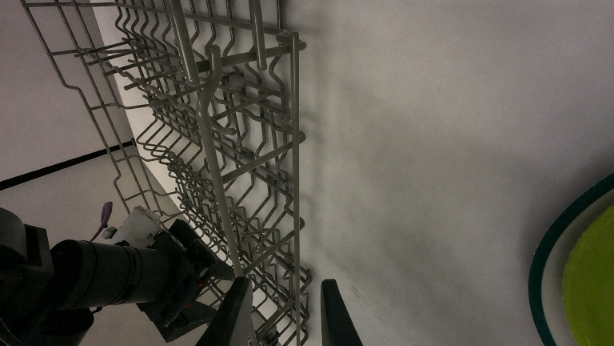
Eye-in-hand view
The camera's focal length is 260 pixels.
3D dist point (x=565, y=333) to the dish rack at pixel (x=185, y=51): 20.2 centimetres.
deeper object, point (x=460, y=276) vs the dish rack at pixel (x=185, y=51): Point (x=460, y=276).
closest to lens, point (x=565, y=333) or point (x=612, y=125): Point (x=612, y=125).
closest between point (x=457, y=119) and point (x=592, y=164): Point (x=592, y=164).
measured depth of point (x=383, y=258): 20.9 centimetres.
